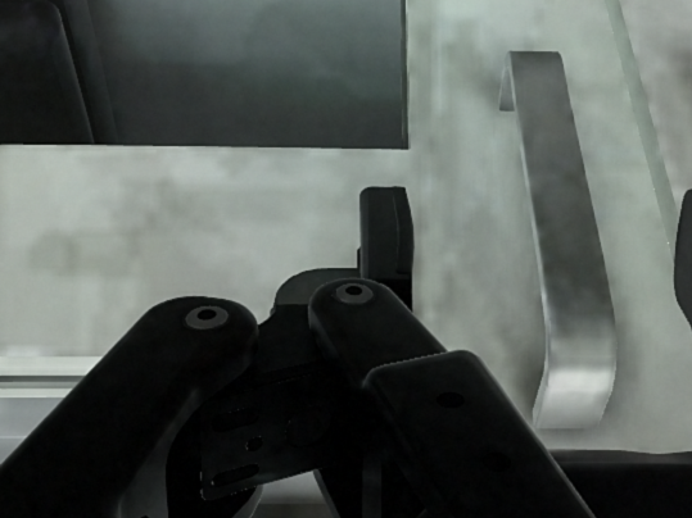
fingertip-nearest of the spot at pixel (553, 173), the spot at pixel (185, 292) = the spot at pixel (553, 173)
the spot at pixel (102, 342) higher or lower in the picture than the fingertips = lower
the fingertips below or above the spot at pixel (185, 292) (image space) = above
